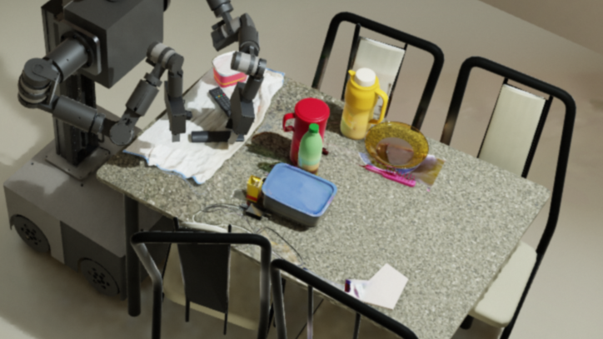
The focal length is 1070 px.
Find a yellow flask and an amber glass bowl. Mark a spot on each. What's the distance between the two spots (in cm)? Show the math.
Yellow flask: at (365, 104), depth ≈ 340.8 cm
Amber glass bowl: at (388, 139), depth ≈ 353.3 cm
Gap across the image ≈ 14.8 cm
Depth gap = 353.3 − 340.8 = 12.5 cm
Total distance = √(gap across the image² + depth gap²) = √(14.8² + 12.5²) = 19.4 cm
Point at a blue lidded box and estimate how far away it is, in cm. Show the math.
Pixel: (296, 181)
Opposite edges: (268, 176), (330, 203)
Size in the image = √((330 − 268)² + (203 − 176)²) = 68 px
Real size ≈ 21.1 cm
Depth = focal length × real size / size in the image = 1070 × 21.1 / 68 = 332.0 cm
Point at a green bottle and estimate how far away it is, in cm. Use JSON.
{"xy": [311, 147], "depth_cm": 326.2}
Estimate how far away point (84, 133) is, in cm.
392.9
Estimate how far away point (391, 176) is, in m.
3.416
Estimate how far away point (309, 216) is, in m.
3.238
